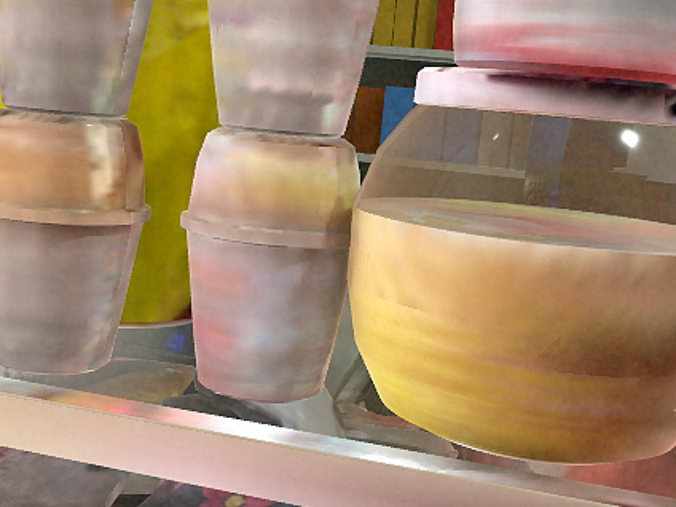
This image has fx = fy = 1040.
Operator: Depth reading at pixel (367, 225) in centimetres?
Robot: around 39.9 cm
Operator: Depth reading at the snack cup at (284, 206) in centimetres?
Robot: around 40.8 cm
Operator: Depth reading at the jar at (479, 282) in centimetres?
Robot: around 36.0 cm
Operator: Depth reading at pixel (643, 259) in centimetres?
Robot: around 35.3 cm
